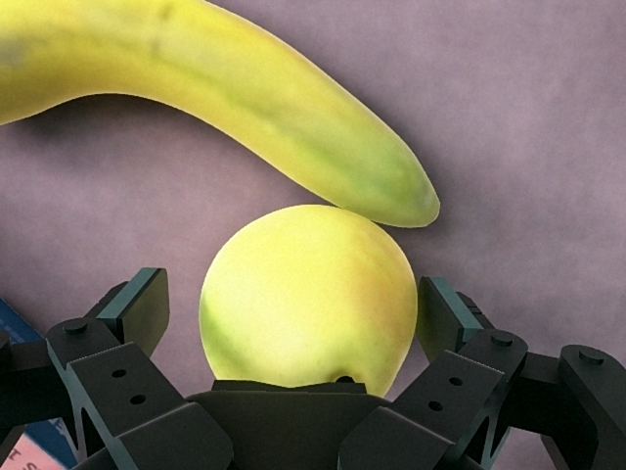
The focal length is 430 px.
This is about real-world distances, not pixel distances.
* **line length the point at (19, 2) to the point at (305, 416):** 14.7 centimetres
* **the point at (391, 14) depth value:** 16.6 centimetres
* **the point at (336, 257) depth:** 12.5 centimetres
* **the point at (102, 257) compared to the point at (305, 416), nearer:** the point at (305, 416)
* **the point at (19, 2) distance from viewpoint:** 13.3 centimetres
